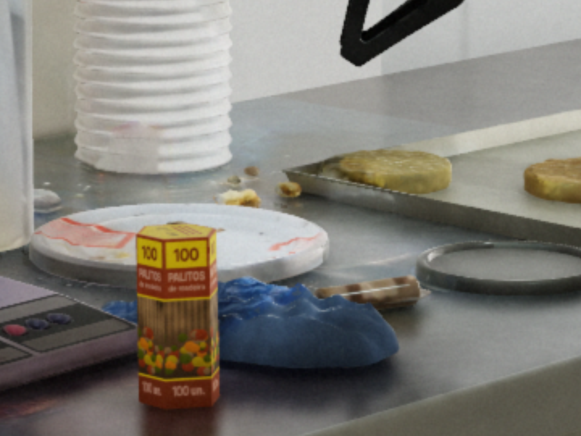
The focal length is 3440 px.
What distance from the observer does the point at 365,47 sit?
2.052m

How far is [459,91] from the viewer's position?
248.7cm

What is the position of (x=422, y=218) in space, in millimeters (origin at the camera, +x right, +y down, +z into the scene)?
(79, 0, 2064)

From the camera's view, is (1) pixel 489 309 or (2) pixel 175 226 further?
(1) pixel 489 309

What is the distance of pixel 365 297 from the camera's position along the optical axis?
182.9 centimetres

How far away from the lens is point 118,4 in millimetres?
2170

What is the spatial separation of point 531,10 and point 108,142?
576 mm

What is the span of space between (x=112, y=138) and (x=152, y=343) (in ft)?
1.852

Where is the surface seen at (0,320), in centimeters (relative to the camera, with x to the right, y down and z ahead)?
(-14.6, 5.2, 173.0)

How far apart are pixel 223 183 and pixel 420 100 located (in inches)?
12.64

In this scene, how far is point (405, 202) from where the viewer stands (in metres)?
2.067

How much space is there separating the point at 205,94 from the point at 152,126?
41 mm

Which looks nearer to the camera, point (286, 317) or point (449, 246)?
point (286, 317)

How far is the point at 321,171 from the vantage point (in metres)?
2.155

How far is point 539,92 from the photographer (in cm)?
248.2

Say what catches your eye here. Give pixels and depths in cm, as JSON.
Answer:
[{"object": "lilac digital kitchen scale", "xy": [25, 338], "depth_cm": 170.9}, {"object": "blue cloth", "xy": [263, 312], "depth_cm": 173.1}]

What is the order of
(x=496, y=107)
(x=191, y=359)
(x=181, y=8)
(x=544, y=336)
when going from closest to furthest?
(x=191, y=359)
(x=544, y=336)
(x=181, y=8)
(x=496, y=107)

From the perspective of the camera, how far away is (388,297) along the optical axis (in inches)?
72.19
